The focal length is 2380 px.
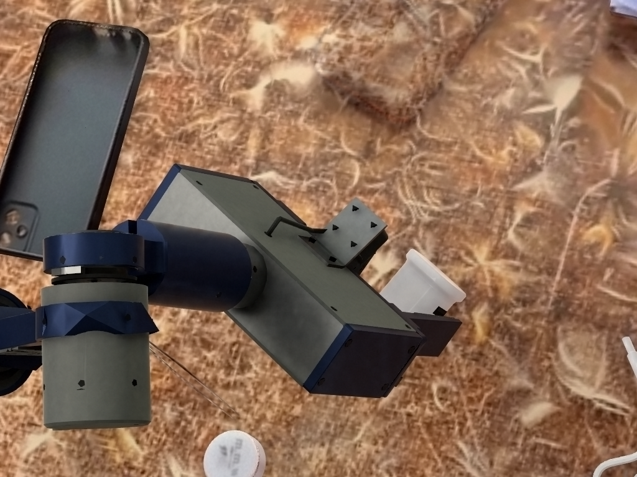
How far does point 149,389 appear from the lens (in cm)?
118.6

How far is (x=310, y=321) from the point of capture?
1.282m

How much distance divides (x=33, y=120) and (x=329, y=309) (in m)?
0.423

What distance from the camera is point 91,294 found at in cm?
116.8

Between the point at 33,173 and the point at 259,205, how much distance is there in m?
0.298

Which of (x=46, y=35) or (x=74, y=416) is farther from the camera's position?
(x=46, y=35)

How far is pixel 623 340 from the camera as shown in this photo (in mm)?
1418

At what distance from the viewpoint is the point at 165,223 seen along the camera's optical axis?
123.7cm

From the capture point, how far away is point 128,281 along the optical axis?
1.202 metres

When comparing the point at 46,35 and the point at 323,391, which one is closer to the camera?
the point at 323,391

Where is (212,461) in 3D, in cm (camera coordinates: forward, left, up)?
(150.2, 6.7, -14.1)

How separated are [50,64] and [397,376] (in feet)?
1.395

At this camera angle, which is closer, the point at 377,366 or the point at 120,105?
the point at 377,366

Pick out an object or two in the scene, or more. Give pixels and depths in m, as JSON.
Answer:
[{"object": "black phone case", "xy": [71, 148], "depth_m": 1.611}, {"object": "white cable", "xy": [632, 458], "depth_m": 1.401}]

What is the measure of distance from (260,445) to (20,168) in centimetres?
27.3

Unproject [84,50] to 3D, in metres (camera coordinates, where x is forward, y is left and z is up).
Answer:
(1.630, 0.160, 0.129)

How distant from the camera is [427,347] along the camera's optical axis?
1428 mm

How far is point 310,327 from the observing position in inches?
50.47
